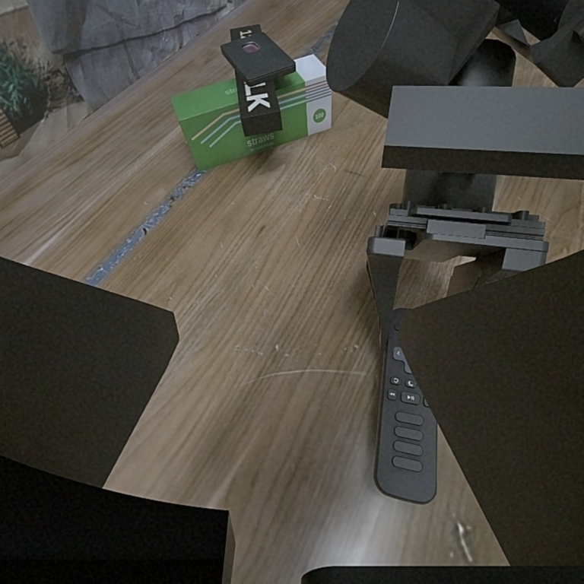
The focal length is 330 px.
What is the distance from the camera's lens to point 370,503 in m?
0.240

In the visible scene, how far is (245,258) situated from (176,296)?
8.5 centimetres

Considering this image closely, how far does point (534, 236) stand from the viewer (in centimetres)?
17.3

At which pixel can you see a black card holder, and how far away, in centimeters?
(247,57), 39.0 centimeters

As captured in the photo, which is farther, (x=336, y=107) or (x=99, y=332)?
(x=336, y=107)

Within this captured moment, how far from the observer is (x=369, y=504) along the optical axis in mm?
240

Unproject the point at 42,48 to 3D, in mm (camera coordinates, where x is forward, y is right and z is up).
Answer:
(445, -341, 333)

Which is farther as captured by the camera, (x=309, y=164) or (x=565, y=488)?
(x=309, y=164)

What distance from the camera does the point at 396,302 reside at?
1.054 ft

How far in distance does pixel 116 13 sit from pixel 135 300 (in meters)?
0.701

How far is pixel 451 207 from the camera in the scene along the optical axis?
0.196 meters

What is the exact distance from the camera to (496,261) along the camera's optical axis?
0.586 feet

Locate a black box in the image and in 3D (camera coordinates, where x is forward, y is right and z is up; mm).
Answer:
[264,107], at (349, -30, 197)

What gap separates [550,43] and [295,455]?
0.985 feet

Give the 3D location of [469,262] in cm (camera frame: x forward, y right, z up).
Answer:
(22.8, 12.4, 2.0)

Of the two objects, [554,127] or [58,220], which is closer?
[554,127]

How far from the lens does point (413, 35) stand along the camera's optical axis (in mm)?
159

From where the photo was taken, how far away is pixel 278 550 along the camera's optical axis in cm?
23.1

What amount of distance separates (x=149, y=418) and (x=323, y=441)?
0.500 feet
